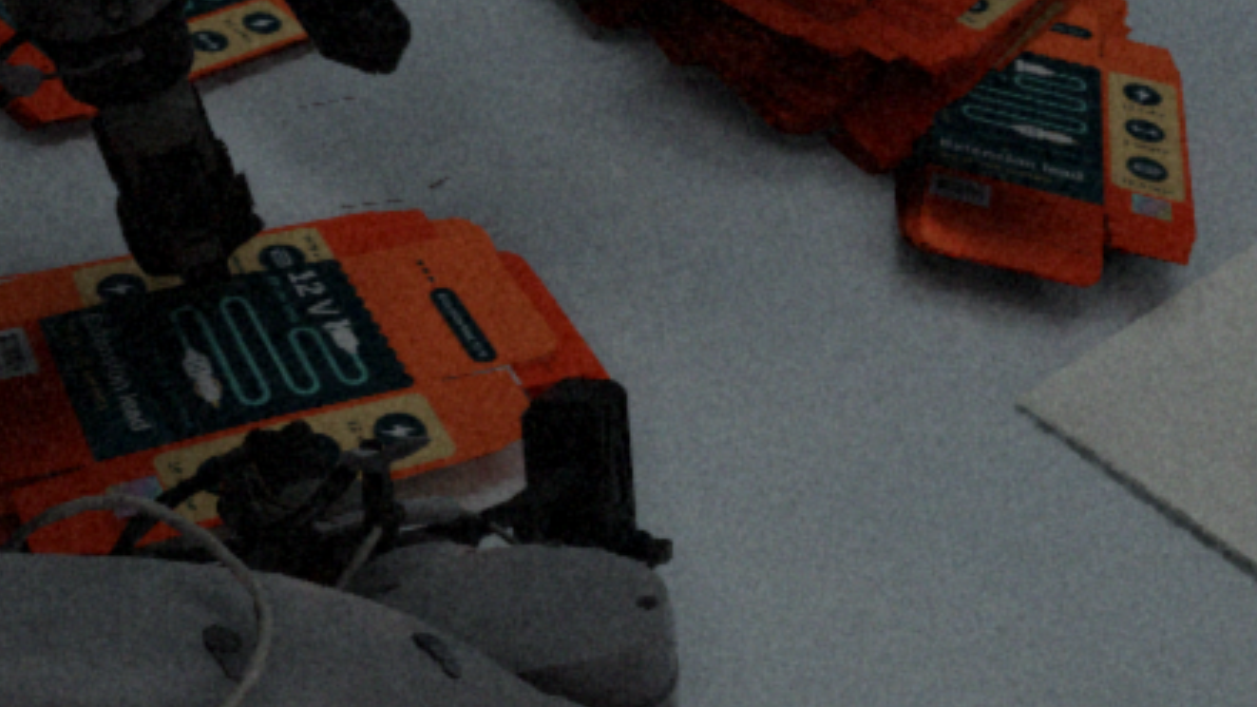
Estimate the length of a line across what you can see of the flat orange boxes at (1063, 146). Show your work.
Actual span ~ 17.8 cm
Edges: (900, 163), (1185, 135)
Span in pixels = sqrt((1185 - 900)**2 + (163 - 135)**2) = 286 px
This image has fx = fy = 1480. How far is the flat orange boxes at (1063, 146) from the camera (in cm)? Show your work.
Depth = focal length * actual span / span in pixels = 1480 * 17.8 / 286 = 92.1 cm
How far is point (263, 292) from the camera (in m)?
0.719
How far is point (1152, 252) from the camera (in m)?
0.811
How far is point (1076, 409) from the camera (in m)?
0.747
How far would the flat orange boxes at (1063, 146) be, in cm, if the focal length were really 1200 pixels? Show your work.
Depth = focal length * actual span / span in pixels = 1200 * 17.8 / 286 = 74.7 cm
